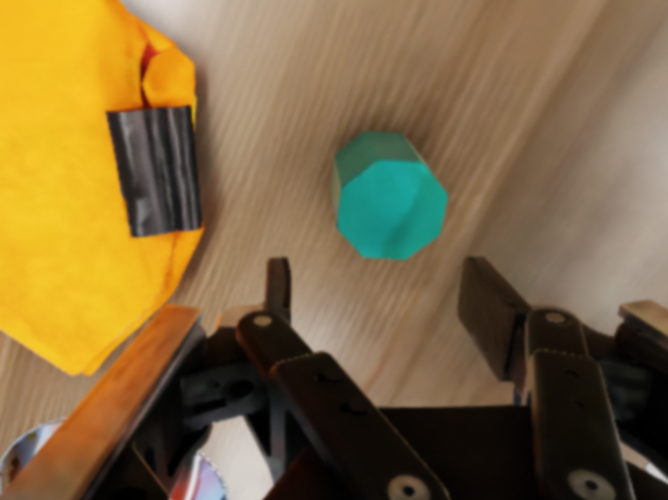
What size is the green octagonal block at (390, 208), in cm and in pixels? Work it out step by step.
Real span ≈ 5.1 cm
Opposite edges: (346, 146), (420, 249)
Span in the image = √((420 - 346)² + (249 - 146)²) = 127 px
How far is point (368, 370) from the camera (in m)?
0.26
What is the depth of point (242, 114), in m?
0.21
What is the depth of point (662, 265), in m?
0.24
